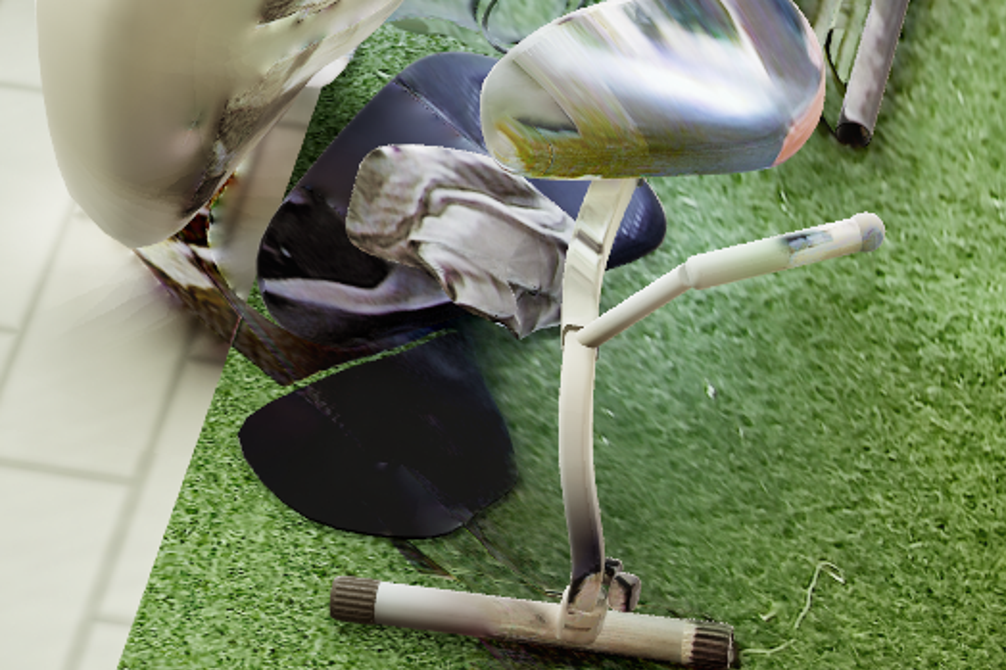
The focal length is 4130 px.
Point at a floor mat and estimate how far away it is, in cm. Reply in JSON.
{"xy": [438, 421], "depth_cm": 481.5}
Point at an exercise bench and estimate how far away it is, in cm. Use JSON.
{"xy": [573, 119], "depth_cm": 457.1}
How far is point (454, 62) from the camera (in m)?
5.173
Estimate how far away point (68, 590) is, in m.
4.655
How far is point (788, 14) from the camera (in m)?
4.687
